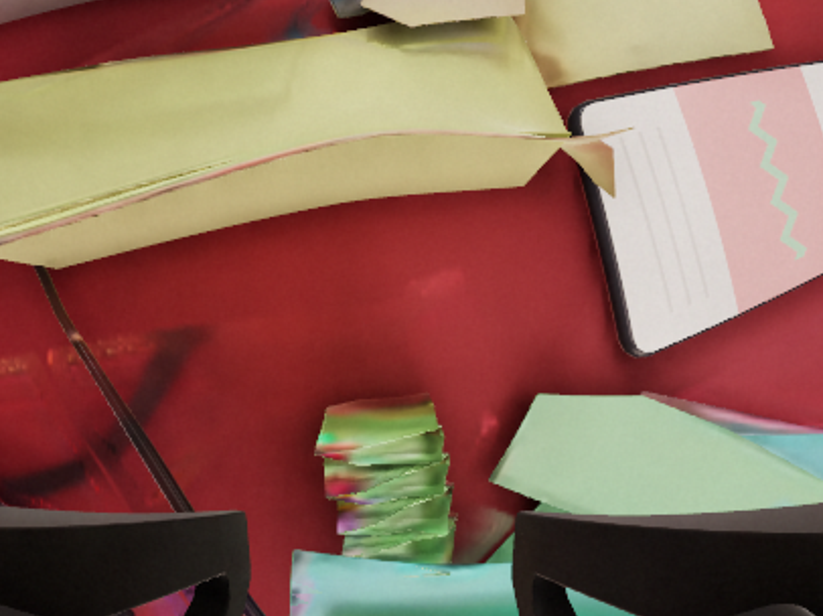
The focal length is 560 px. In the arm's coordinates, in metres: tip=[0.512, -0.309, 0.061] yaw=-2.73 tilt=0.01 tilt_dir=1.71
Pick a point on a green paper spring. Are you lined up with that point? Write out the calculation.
Green paper spring: pixel (394, 469)
Where the gripper would land: (383, 453)
Gap right in the image ≈ 0.002 m
Gap up in the image ≈ -0.002 m
Image right, in the arm's axes = (cos(yaw), sin(yaw)) = (cos(-2.73), sin(-2.73)) = (-0.916, -0.400)
Image up, in the arm's axes = (-sin(yaw), cos(yaw)) = (0.400, -0.916)
Move = gap right * image right + gap up * image up = 0.002 * (-0.916, -0.400) + (-0.002) * (0.400, -0.916) = (-0.003, 0.001) m
Goal = tip + move = (0.512, -0.309) + (-0.003, 0.001) = (0.509, -0.308) m
Distance to move = sqrt((-0.003)^2 + 0.001^2) = 0.003 m
Lined up (within 0.02 m)? 0.003 < 0.02, so yes
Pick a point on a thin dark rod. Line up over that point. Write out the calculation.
Thin dark rod: pixel (165, 477)
Where the gripper would land: (383, 453)
Gap right in the image ≈ -0.058 m
Gap up in the image ≈ -0.005 m
Image right, in the arm's axes = (cos(yaw), sin(yaw)) = (cos(-2.73), sin(-2.73)) = (-0.916, -0.400)
Image up, in the arm's axes = (-sin(yaw), cos(yaw)) = (0.400, -0.916)
Move = gap right * image right + gap up * image up = -0.058 * (-0.916, -0.400) + (-0.005) * (0.400, -0.916) = (0.051, 0.028) m
Goal = tip + move = (0.512, -0.309) + (0.051, 0.028) = (0.563, -0.281) m
Distance to move = sqrt(0.051^2 + 0.028^2) = 0.058 m
Lined up before the move (within 0.02 m)? 0.058 >= 0.02, so no
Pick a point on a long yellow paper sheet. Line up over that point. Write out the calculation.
Long yellow paper sheet: pixel (35, 171)
Where the gripper would land: (383, 453)
Gap right in the image ≈ -0.089 m
Gap up in the image ≈ 0.075 m
Image right, in the arm's axes = (cos(yaw), sin(yaw)) = (cos(-2.73), sin(-2.73)) = (-0.916, -0.400)
Image up, in the arm's axes = (-sin(yaw), cos(yaw)) = (0.400, -0.916)
Move = gap right * image right + gap up * image up = -0.089 * (-0.916, -0.400) + 0.075 * (0.400, -0.916) = (0.112, -0.033) m
Goal = tip + move = (0.512, -0.309) + (0.112, -0.033) = (0.624, -0.342) m
Distance to move = sqrt(0.112^2 + (-0.033)^2) = 0.117 m
Lined up before the move (within 0.02 m)? 0.117 >= 0.02, so no
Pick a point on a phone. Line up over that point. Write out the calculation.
Phone: pixel (722, 169)
Where the gripper would land: (383, 453)
Gap right in the image ≈ 0.109 m
Gap up in the image ≈ 0.083 m
Image right, in the arm's axes = (cos(yaw), sin(yaw)) = (cos(-2.73), sin(-2.73)) = (-0.916, -0.400)
Image up, in the arm's axes = (-sin(yaw), cos(yaw)) = (0.400, -0.916)
Move = gap right * image right + gap up * image up = 0.109 * (-0.916, -0.400) + 0.083 * (0.400, -0.916) = (-0.067, -0.120) m
Goal = tip + move = (0.512, -0.309) + (-0.067, -0.120) = (0.445, -0.429) m
Distance to move = sqrt((-0.067)^2 + (-0.120)^2) = 0.137 m
Lined up before the move (within 0.02 m)? 0.137 >= 0.02, so no
